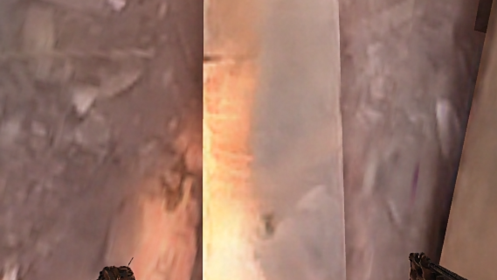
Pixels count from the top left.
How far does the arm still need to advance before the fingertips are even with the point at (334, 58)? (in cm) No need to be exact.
5
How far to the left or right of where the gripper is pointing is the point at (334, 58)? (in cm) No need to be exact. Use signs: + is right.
3
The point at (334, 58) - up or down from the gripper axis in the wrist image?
up
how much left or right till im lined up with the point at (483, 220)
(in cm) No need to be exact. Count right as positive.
9
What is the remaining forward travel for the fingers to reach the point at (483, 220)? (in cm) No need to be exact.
2
